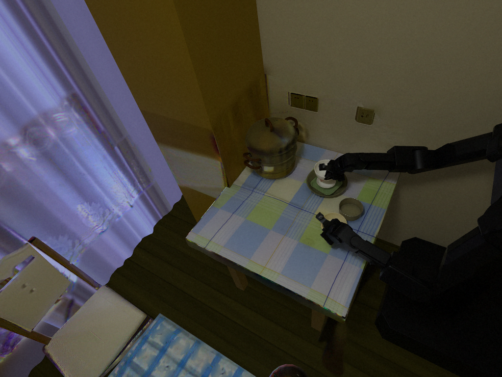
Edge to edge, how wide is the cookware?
0.9 ft.
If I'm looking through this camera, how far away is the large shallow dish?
5.3 ft.
